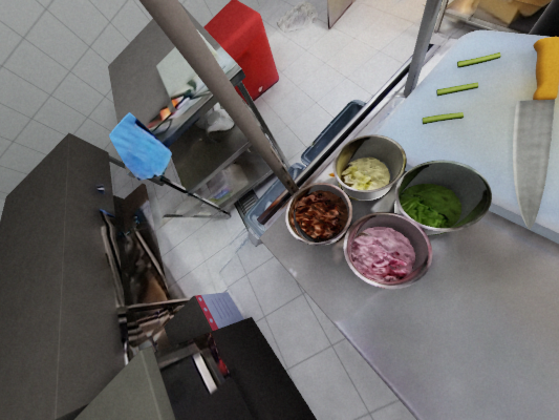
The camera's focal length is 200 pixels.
Looking at this photo, is the spot at <502, 404> or the white cutting board at <490, 156> farther from where the picture was taken? Answer: the white cutting board at <490, 156>
Looking at this photo, is the spot at <239, 369> or the pink chopped food at <389, 249> farther from where the picture was taken? Answer: the spot at <239, 369>
Looking at this photo, is the spot at <98, 253> or the spot at <472, 213> farther from where the picture was taken? Answer: the spot at <98, 253>
Looking at this photo, is the knife at <533, 174> or the spot at <25, 280> farther from where the picture was taken? Answer: the spot at <25, 280>
Looking at this photo, is the steel container at <396, 155> or the spot at <346, 101> farther from where the picture was taken? Answer: the spot at <346, 101>
How far is the spot at <152, 127> from me, looking through this camera? Answer: 35.4 in
How long would a straight line from the pink chopped food at <389, 249> to the steel container at <396, 155> be? Answer: 7.3 in
